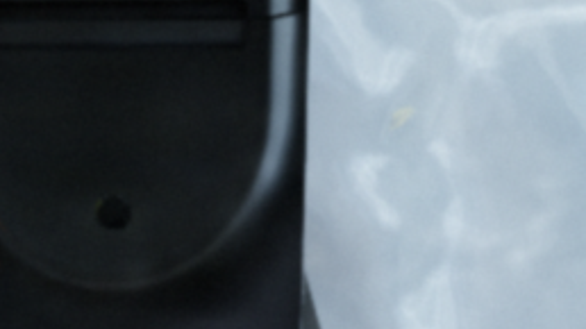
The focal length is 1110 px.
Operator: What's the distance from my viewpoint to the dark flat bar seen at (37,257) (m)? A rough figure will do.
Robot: 0.13
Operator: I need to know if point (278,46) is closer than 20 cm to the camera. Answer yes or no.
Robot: yes
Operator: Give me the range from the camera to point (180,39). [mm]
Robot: 124
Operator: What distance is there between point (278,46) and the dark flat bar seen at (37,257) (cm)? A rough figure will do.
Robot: 4
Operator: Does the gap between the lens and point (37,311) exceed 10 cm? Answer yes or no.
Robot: yes
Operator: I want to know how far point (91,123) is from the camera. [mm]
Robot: 125
